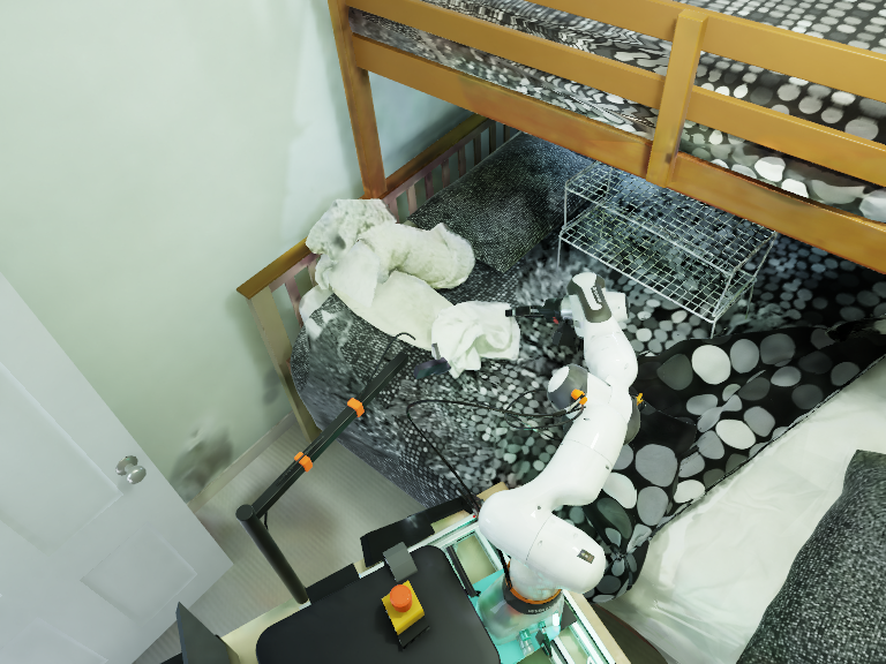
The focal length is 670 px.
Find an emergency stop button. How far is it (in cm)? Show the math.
Position in the image: (400, 598)
Edges: (394, 588), (417, 638)
Span in the image = √((417 − 394)² + (638 − 588)²) = 55 px
Actual span ≈ 11.5 cm
Distance from the camera = focal length × actual span ÷ span in the image = 670 × 11.5 ÷ 55 = 140.1 cm
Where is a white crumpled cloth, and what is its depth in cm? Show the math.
Position in the image: (453, 325)
Edges: (465, 302), (482, 358)
Span in the image = √((482 − 465)² + (358 − 302)²) = 59 px
Actual span ≈ 17.6 cm
Distance from the camera = focal length × actual span ÷ span in the image = 670 × 17.6 ÷ 59 = 199.9 cm
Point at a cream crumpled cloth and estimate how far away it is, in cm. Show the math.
Position in the image: (363, 281)
Edges: (313, 226), (435, 288)
Span in the image = √((435 − 313)² + (288 − 226)²) = 137 px
Actual span ≈ 45.6 cm
Distance from the camera = focal length × actual span ÷ span in the image = 670 × 45.6 ÷ 137 = 223.0 cm
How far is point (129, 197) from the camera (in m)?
1.803
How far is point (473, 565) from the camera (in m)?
1.648
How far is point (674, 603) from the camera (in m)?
1.627
